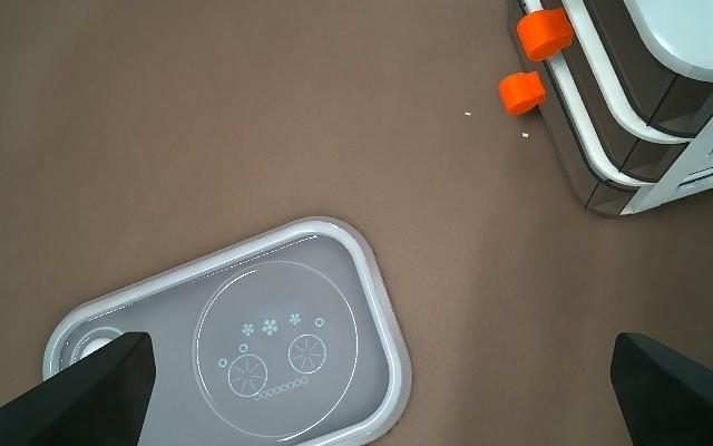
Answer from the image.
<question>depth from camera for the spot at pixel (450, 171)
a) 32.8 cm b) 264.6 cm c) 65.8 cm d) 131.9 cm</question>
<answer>a)</answer>
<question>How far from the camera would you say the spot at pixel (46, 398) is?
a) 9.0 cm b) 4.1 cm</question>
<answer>a)</answer>
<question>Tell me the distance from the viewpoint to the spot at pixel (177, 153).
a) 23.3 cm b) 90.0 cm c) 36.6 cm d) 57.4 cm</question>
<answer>c)</answer>
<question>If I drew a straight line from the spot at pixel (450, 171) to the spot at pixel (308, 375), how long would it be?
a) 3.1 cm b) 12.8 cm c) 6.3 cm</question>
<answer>b)</answer>
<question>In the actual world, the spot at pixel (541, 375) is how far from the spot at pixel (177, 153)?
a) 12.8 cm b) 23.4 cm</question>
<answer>b)</answer>
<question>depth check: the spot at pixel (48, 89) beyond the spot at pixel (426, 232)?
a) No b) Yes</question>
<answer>b)</answer>
